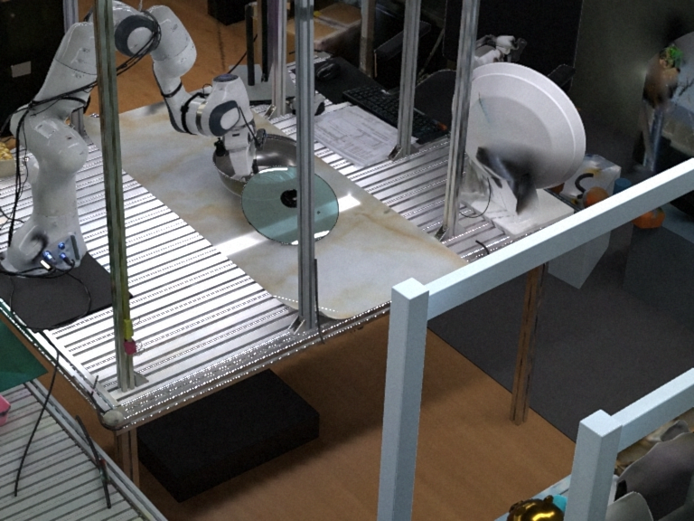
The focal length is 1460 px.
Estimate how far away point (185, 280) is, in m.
3.686
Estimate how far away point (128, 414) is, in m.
3.254
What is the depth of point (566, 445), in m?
4.336
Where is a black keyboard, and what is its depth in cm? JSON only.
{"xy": [380, 101], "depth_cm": 445.6}
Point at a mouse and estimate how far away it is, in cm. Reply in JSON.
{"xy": [327, 69], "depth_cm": 460.0}
